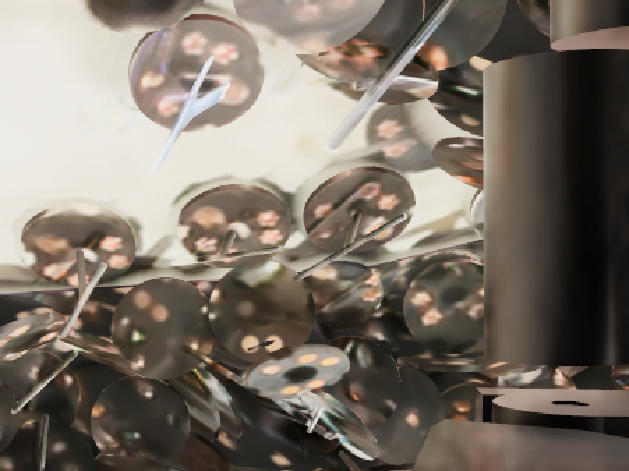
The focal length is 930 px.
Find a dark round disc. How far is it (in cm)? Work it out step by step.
Pixel: (244, 238)
Opposite edges: (177, 225), (291, 225)
Size in pixels = 291 − 177 = 114 px
Physical size ≈ 2.5 cm
Depth = focal length × physical size ÷ size in pixels = 930 × 2.5 ÷ 114 = 20.4 cm
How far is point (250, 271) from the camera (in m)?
0.219
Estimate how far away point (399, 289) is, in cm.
23.3
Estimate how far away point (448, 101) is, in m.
0.181
